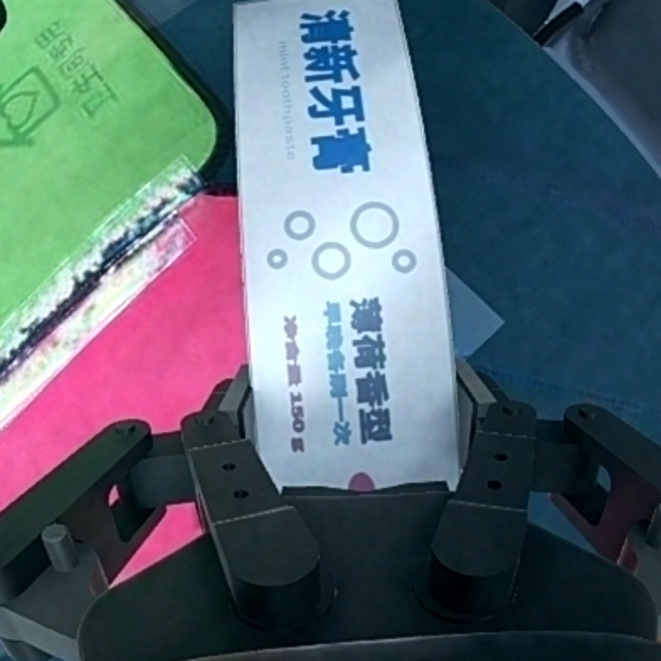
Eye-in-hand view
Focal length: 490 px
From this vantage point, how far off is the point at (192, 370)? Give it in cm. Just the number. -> 26.4
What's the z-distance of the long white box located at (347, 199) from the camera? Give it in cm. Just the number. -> 13.4
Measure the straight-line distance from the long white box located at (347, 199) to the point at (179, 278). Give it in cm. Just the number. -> 16.1
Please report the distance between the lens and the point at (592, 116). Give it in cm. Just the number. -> 26.9
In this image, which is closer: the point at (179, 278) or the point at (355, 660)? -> point at (355, 660)
